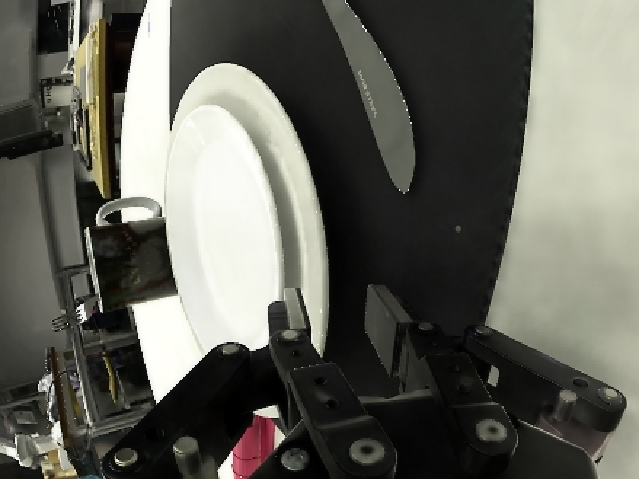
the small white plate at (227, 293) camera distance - 0.289 m
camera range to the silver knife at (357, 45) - 0.161 m
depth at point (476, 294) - 0.139 m
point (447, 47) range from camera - 0.130 m
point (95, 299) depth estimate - 0.377 m
